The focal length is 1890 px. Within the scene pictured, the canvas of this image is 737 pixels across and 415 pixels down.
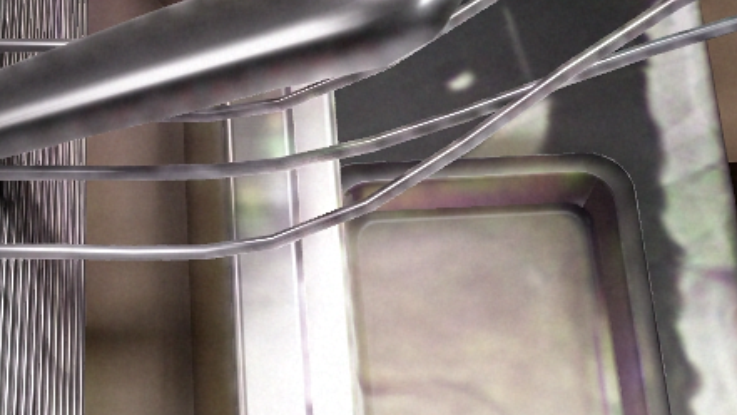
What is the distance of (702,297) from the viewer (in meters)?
0.54

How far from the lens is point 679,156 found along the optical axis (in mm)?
560

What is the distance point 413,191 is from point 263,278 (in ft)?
0.44

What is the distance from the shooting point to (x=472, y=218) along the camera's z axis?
54.1cm

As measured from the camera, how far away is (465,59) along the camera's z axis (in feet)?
1.86

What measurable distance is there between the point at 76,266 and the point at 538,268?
0.14 meters

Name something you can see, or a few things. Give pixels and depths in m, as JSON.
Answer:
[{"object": "wire fry basket", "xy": [40, 389], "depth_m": 0.411}]

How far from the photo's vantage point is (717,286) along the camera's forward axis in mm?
543

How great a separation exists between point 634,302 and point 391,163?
77mm

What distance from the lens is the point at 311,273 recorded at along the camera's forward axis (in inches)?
16.18

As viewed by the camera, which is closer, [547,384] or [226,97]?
[226,97]

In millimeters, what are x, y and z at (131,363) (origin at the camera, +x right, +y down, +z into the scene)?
(-60, 40, 481)

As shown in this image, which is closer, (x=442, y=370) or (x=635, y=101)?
(x=442, y=370)

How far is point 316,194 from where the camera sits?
0.42 meters

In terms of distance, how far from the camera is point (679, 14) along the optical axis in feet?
1.90

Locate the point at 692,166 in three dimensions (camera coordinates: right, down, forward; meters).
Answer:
(0.095, -0.012, 0.558)

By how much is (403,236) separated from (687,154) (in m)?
0.09

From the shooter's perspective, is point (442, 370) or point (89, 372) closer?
point (89, 372)
